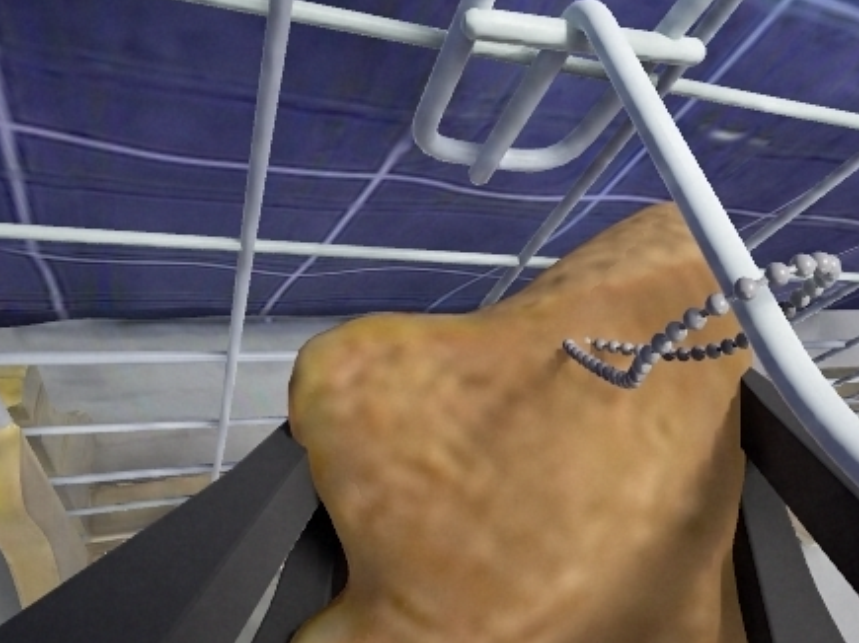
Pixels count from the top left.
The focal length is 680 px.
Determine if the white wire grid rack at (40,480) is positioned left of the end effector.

Yes

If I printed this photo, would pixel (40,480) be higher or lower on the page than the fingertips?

Pixel (40,480) is lower in the photo.

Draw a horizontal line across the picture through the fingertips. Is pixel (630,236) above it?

Yes.

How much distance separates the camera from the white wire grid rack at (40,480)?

The white wire grid rack at (40,480) sits about 18.5 cm away.

